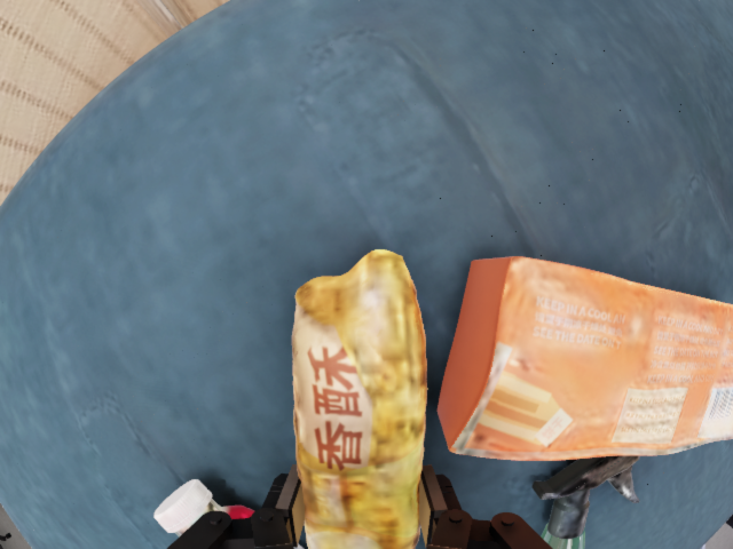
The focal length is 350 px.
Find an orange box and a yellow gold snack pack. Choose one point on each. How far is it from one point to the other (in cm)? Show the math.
Orange box: pixel (529, 387), depth ≈ 12.4 cm
Yellow gold snack pack: pixel (379, 434), depth ≈ 12.2 cm
Gap across the image ≈ 6.2 cm
Depth gap = 12.4 - 12.2 = 0.2 cm
Total distance = √(gap across the image² + depth gap²) = √(6.2² + 0.2²) = 6.2 cm
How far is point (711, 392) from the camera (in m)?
0.122
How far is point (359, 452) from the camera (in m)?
0.121
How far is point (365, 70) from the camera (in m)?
0.174
